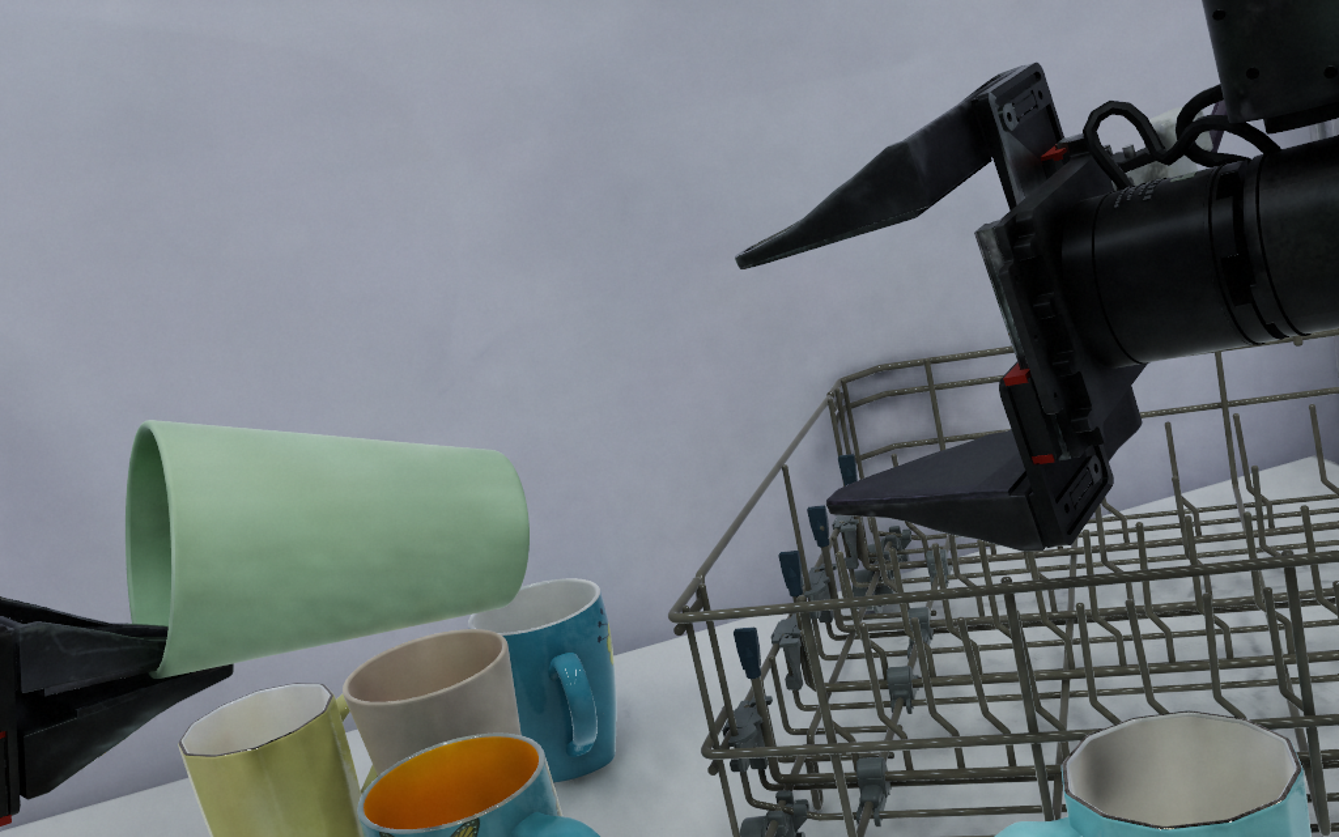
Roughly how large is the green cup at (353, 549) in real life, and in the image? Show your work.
Physical size ≈ 14.8 cm
Edges: (125, 549), (529, 549)
Size in pixels = 529 − 125 = 404 px
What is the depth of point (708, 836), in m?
0.761
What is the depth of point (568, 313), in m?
0.994
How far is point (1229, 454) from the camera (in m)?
0.983
